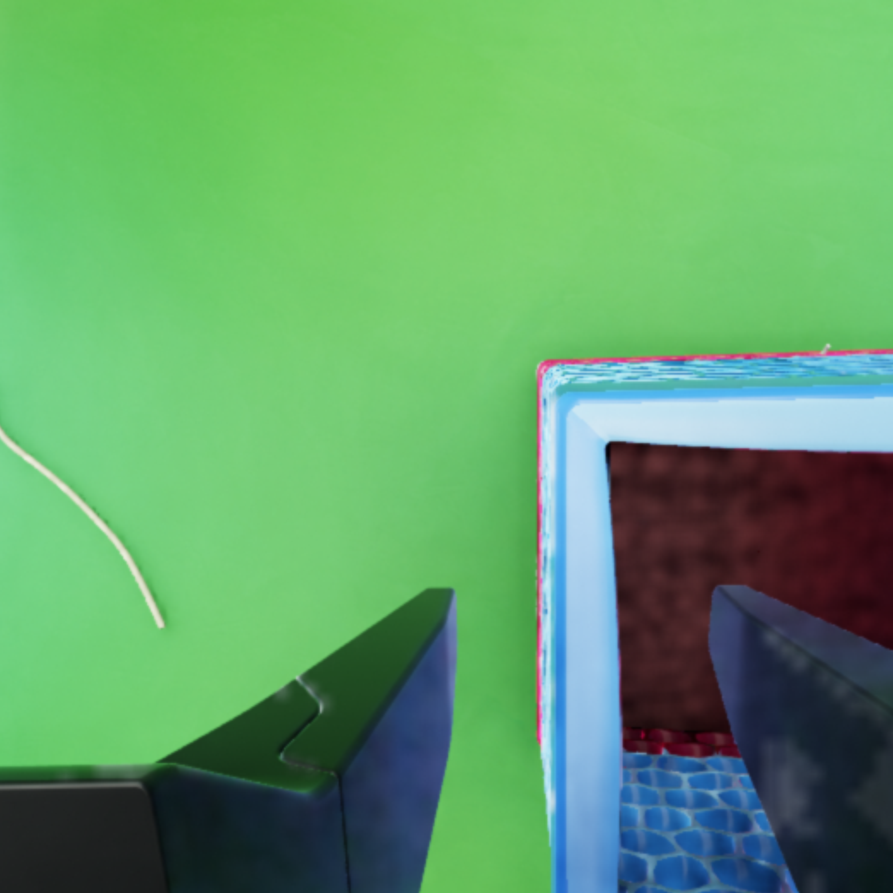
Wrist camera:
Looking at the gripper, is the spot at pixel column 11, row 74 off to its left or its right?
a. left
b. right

a.

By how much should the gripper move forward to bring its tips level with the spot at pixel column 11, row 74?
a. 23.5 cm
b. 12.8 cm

a.

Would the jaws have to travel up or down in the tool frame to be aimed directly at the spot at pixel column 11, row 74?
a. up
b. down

a.

